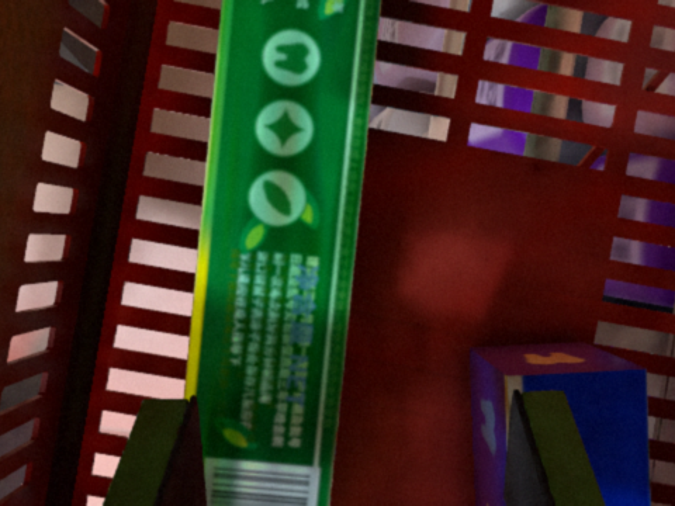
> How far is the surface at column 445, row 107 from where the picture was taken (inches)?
roughly 10.1 inches
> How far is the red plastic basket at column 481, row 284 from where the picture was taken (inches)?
roughly 10.2 inches
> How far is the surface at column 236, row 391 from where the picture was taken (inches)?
roughly 7.9 inches
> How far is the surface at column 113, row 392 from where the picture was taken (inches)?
roughly 10.1 inches
